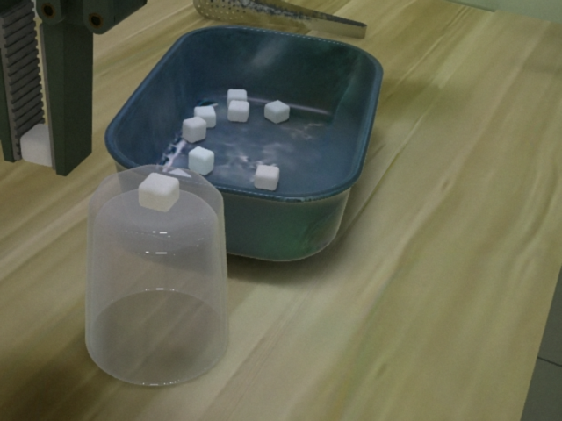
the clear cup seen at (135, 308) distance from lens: 40.6 centimeters.
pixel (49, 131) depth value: 34.7 centimeters.
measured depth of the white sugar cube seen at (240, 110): 66.6 centimeters.
